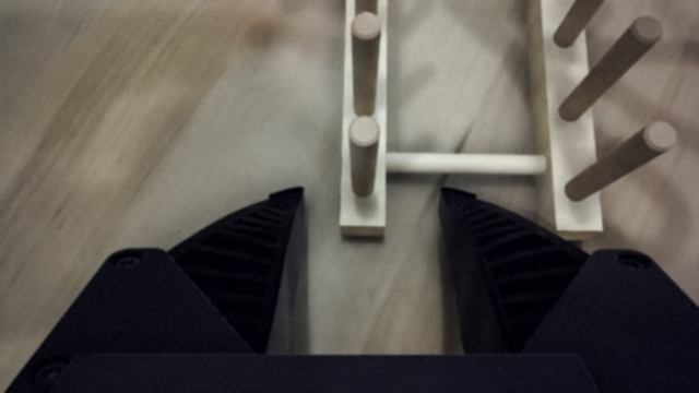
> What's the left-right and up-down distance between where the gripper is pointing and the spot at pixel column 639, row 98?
Slide 0.097 m to the right and 0.033 m up.
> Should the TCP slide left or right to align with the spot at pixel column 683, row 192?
Right.
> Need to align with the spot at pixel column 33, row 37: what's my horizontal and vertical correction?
Go 0.126 m to the left and 0.052 m up.
